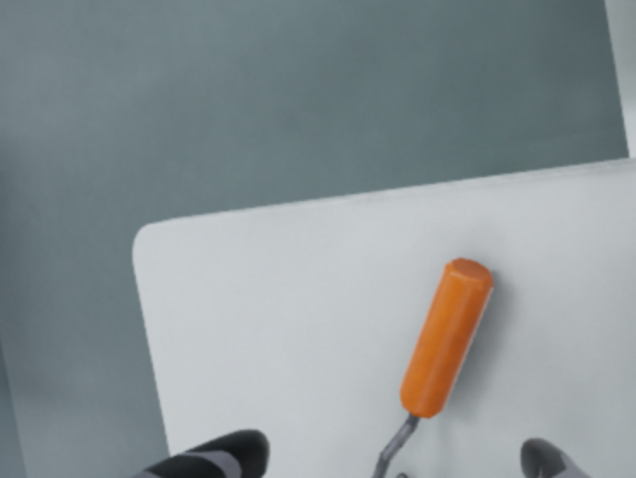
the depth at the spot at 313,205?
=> 16.7 in
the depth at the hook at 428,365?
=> 14.1 in
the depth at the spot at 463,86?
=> 51.9 in
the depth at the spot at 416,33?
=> 53.5 in
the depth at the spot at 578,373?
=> 13.1 in
